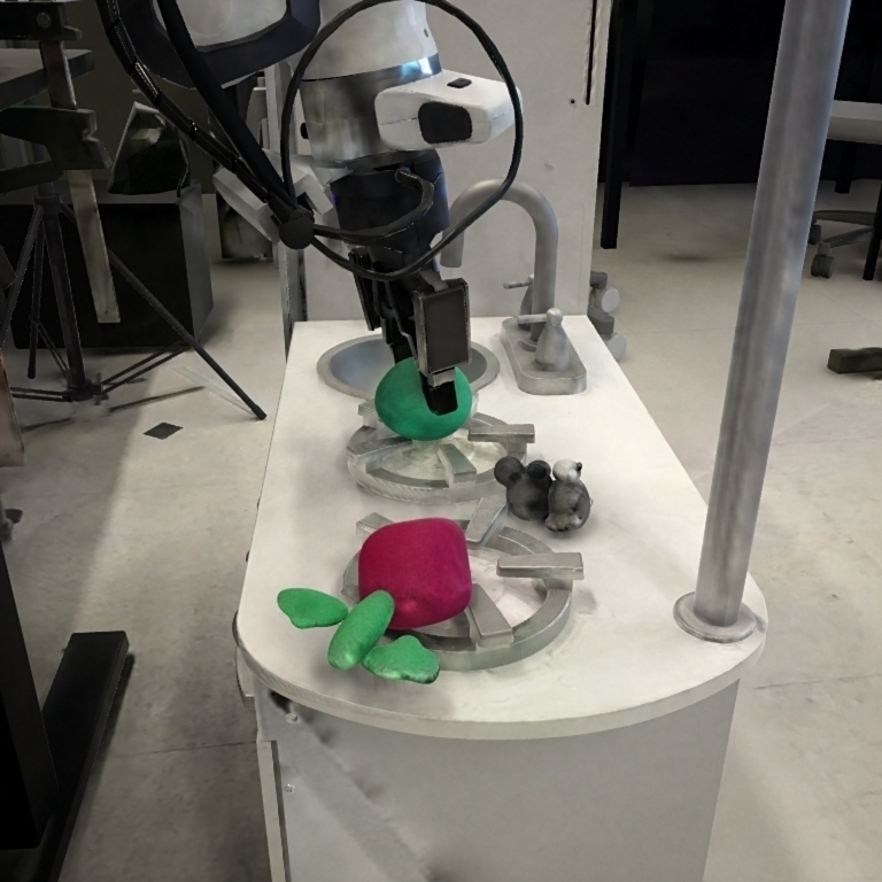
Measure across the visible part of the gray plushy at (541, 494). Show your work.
Physical size ≈ 5.4 cm
Edge pixels: (506, 492), (590, 497)
Size in pixels = sqrt((590 - 506)^2 + (497 - 492)^2) = 84 px
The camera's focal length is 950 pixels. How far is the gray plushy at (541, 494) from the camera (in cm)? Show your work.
Distance from the camera = focal length * physical size / size in pixels = 950 * 5.4 / 84 = 61.1 cm
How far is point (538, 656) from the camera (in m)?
0.499
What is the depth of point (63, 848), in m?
0.903
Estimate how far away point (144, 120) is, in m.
2.039
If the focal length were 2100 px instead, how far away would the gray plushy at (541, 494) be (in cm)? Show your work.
Distance from the camera = focal length * physical size / size in pixels = 2100 * 5.4 / 84 = 135.0 cm
